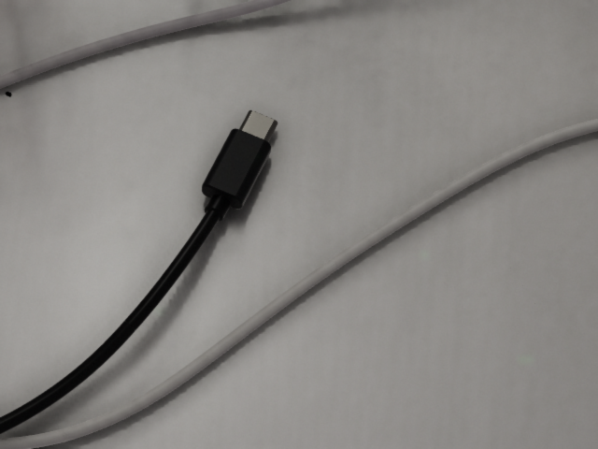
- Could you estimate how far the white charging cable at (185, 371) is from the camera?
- 17.4 inches.
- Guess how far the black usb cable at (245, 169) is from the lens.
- 18.1 inches.
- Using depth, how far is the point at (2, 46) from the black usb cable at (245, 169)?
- 2.9 inches.
